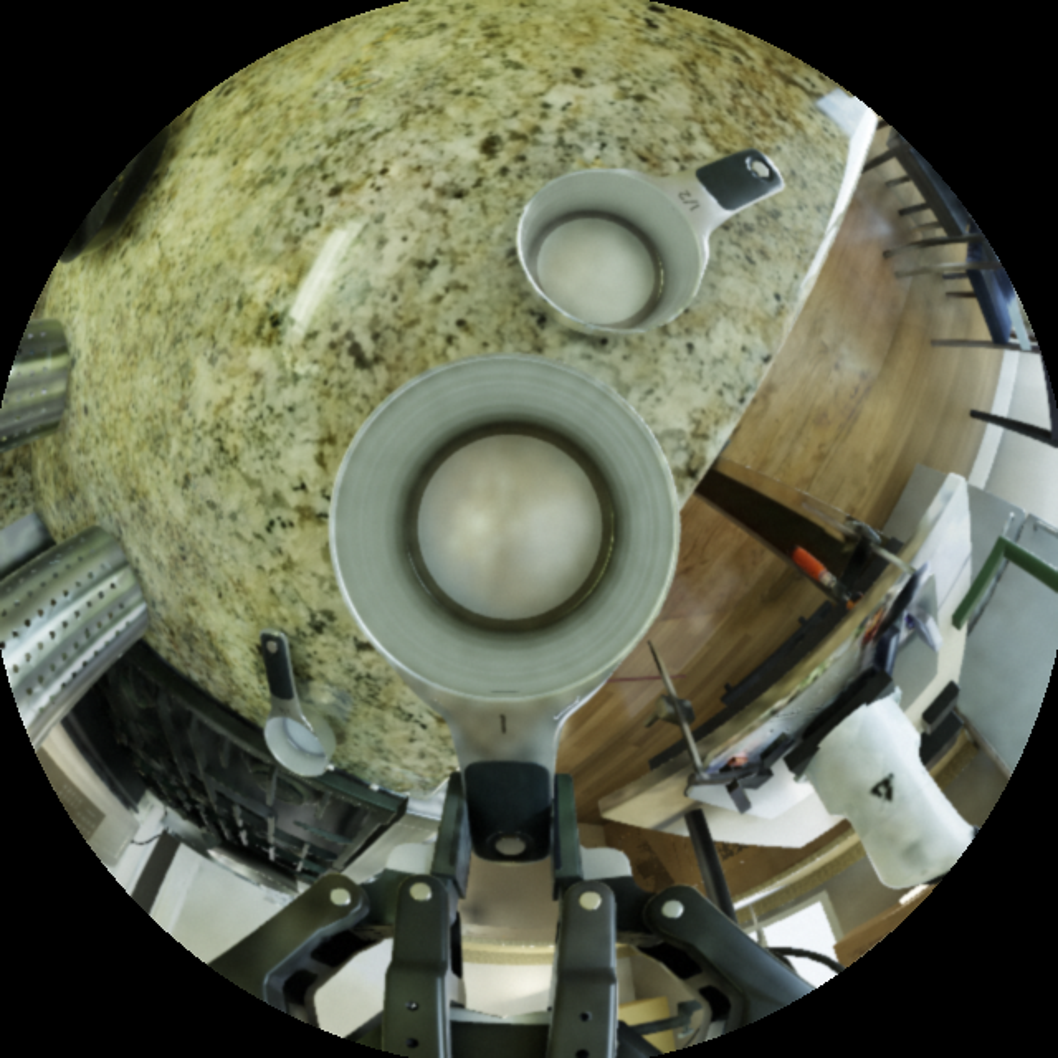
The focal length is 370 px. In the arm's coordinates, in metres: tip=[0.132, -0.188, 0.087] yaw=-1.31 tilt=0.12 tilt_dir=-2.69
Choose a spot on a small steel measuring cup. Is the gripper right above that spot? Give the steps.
Small steel measuring cup: at (291, 746)
Where the gripper would land: (514, 606)
Error right in the image: about -0.194 m
Error up in the image: about -0.144 m
Image right, in the arm's axes = (cos(yaw), sin(yaw)) = (cos(-1.31), sin(-1.31)) = (0.258, -0.966)
Image up, in the arm's axes = (-sin(yaw), cos(yaw)) = (0.966, 0.258)
Move = error right * image right + error up * image up = -0.194 * (0.258, -0.966) + (-0.144) * (0.966, 0.258) = (-0.189, 0.150) m
New position = tip + move = (0.132, -0.188) + (-0.189, 0.150) = (-0.057, -0.038) m
Length of the move = sqrt((-0.189)^2 + 0.150^2) = 0.241 m
Lined up (within 0.02 m)? 0.241 >= 0.02, so no
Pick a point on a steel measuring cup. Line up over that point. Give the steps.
Steel measuring cup: at (612, 232)
Where the gripper would land: (514, 606)
Error right in the image: about 0.046 m
Error up in the image: about 0.194 m
Image right, in the arm's axes = (cos(yaw), sin(yaw)) = (cos(-1.31), sin(-1.31)) = (0.258, -0.966)
Image up, in the arm's axes = (-sin(yaw), cos(yaw)) = (0.966, 0.258)
Move = error right * image right + error up * image up = 0.046 * (0.258, -0.966) + 0.194 * (0.966, 0.258) = (0.199, 0.006) m
New position = tip + move = (0.132, -0.188) + (0.199, 0.006) = (0.331, -0.182) m
Length of the move = sqrt(0.199^2 + 0.006^2) = 0.199 m
Lined up to begin with (within 0.02 m)? 0.199 >= 0.02, so no
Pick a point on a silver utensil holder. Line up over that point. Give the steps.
Silver utensil holder: at (116, 602)
Where the gripper would land: (514, 606)
Error right in the image: about -0.330 m
Error up in the image: about -0.003 m
Image right, in the arm's axes = (cos(yaw), sin(yaw)) = (cos(-1.31), sin(-1.31)) = (0.258, -0.966)
Image up, in the arm's axes = (-sin(yaw), cos(yaw)) = (0.966, 0.258)
Move = error right * image right + error up * image up = -0.330 * (0.258, -0.966) + (-0.003) * (0.966, 0.258) = (-0.088, 0.318) m
New position = tip + move = (0.132, -0.188) + (-0.088, 0.318) = (0.044, 0.130) m
Length of the move = sqrt((-0.088)^2 + 0.318^2) = 0.330 m
Lined up to begin with (within 0.02 m)? 0.330 >= 0.02, so no
